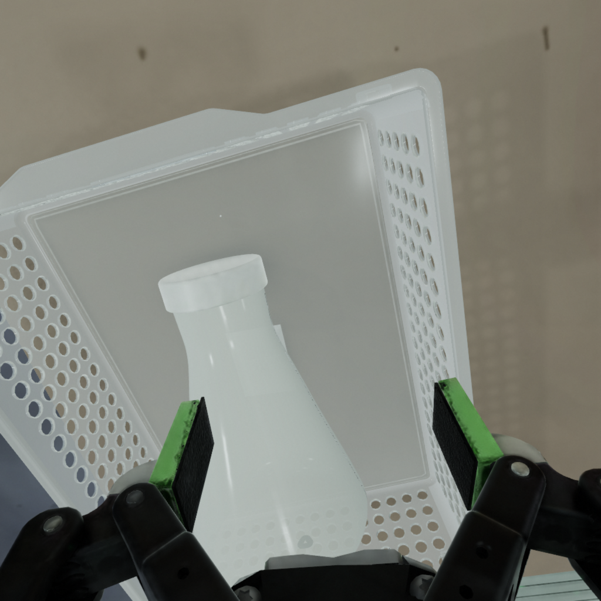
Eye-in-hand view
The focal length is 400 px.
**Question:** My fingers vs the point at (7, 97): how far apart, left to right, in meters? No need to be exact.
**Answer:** Something like 0.15 meters left.

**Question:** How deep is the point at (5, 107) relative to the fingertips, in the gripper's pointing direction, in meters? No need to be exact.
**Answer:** About 0.08 meters along the axis.

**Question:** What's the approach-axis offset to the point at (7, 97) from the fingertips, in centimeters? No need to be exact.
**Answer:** 8 centimeters more.

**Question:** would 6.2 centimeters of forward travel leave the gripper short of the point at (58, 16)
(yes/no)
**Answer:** yes

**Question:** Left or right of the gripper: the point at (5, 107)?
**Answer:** Left, that's it.

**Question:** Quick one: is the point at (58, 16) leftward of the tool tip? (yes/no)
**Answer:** yes

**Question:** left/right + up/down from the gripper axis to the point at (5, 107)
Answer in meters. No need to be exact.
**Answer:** Move the gripper 0.15 meters left and 0.11 meters up.

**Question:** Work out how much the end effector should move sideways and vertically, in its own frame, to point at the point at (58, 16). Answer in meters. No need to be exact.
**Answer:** Move 0.11 meters left and 0.14 meters up.

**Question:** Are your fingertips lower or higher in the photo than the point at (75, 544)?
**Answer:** In the photo, the fingertips appear higher than the point at (75, 544).

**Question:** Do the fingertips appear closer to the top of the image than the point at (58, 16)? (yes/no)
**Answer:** No.

